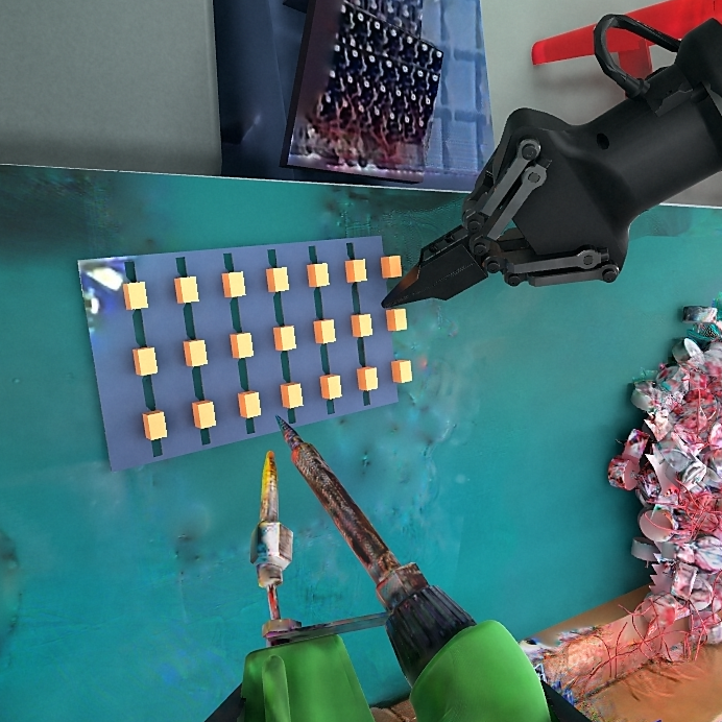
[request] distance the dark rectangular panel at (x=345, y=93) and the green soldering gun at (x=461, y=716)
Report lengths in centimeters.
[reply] 78.8 cm
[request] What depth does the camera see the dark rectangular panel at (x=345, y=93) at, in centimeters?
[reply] 82.1 cm
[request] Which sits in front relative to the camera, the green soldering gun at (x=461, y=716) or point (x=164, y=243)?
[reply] the green soldering gun at (x=461, y=716)
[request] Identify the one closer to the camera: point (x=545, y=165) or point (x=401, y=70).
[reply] point (x=545, y=165)
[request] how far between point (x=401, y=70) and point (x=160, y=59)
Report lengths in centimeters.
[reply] 29.2 cm
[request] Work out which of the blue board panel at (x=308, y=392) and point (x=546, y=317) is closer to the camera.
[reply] the blue board panel at (x=308, y=392)
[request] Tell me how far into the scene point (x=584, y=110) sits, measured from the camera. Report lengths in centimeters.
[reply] 158.9 cm
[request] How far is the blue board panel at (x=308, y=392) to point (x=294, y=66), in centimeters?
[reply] 62.5 cm
